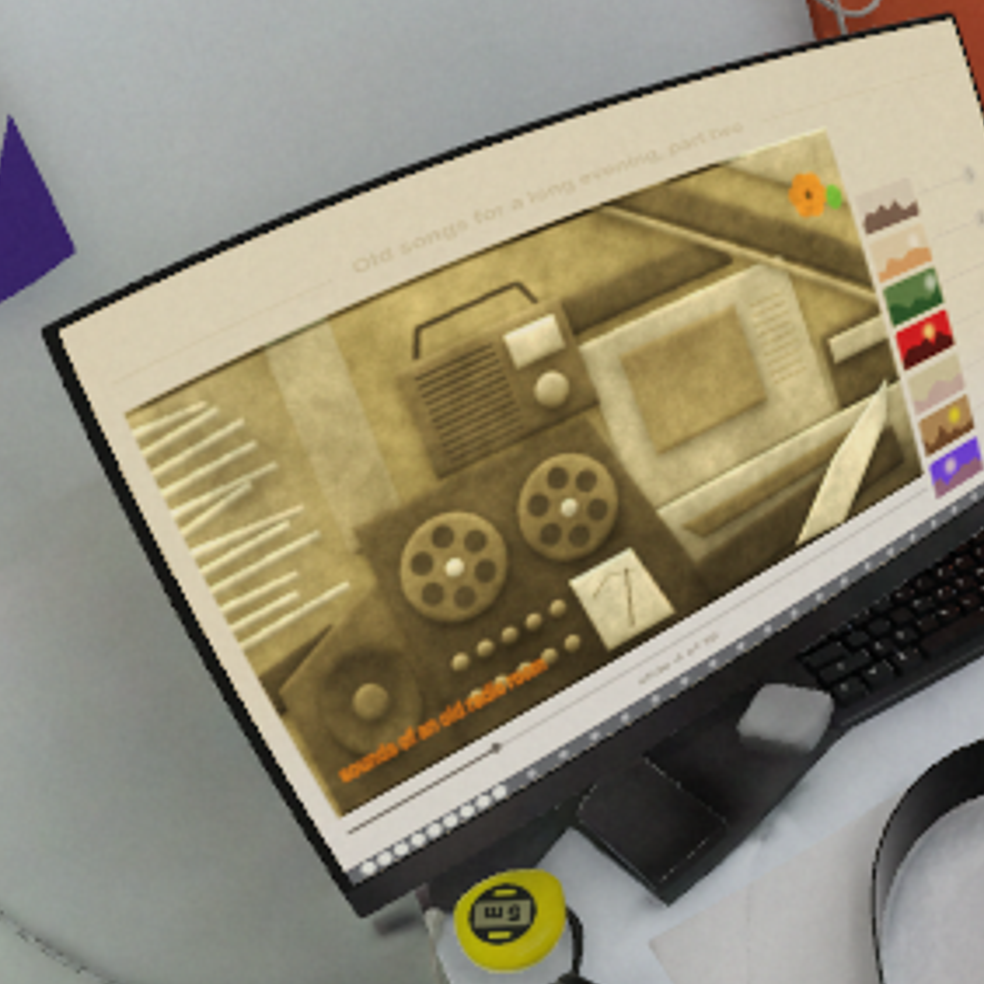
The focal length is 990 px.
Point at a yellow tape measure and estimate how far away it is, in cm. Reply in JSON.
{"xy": [528, 933], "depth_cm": 52.1}
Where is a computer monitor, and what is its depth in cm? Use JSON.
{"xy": [821, 375], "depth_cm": 51.8}
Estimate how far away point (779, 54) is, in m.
0.468
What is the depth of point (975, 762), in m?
0.526
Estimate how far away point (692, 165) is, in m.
0.460
